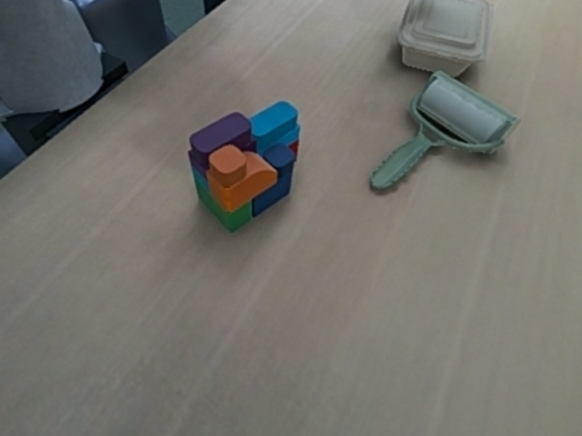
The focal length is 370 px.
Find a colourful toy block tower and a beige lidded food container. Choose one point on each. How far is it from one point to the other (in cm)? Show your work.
Colourful toy block tower: at (229, 158), depth ≈ 33.0 cm
Beige lidded food container: at (415, 59), depth ≈ 55.2 cm
Gap in the image plane ≈ 31.1 cm
Depth gap = 55.2 - 33.0 = 22.2 cm
Distance = √(gap in the image plane² + depth gap²) = √(31.1² + 22.2²) = 38.2 cm
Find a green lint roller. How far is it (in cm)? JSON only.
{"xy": [472, 109], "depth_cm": 44.8}
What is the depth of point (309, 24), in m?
0.637
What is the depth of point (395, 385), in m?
0.314
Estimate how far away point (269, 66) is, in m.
0.567
